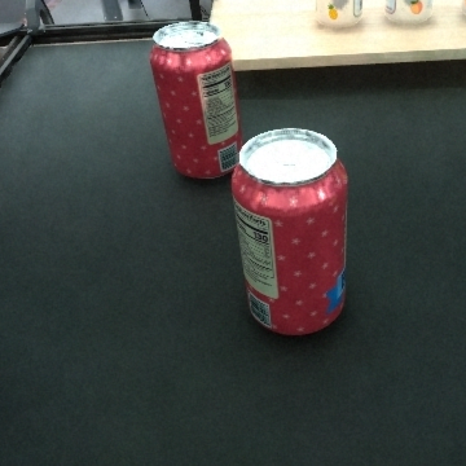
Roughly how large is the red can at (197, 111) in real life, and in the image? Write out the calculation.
Physical size ~ 13.0 cm
Opposite edges: (187, 22), (205, 178)
Size in the image = sqrt((205 - 187)**2 + (178 - 22)**2) = 157 px
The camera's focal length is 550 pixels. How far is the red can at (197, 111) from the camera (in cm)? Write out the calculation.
Depth = focal length * physical size / size in the image = 550 * 13.0 / 157 = 45.5 cm
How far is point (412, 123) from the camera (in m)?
0.57
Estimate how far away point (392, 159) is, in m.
0.52
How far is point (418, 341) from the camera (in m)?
0.36
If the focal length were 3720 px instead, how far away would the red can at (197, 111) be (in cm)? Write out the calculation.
Depth = focal length * physical size / size in the image = 3720 * 13.0 / 157 = 308.0 cm
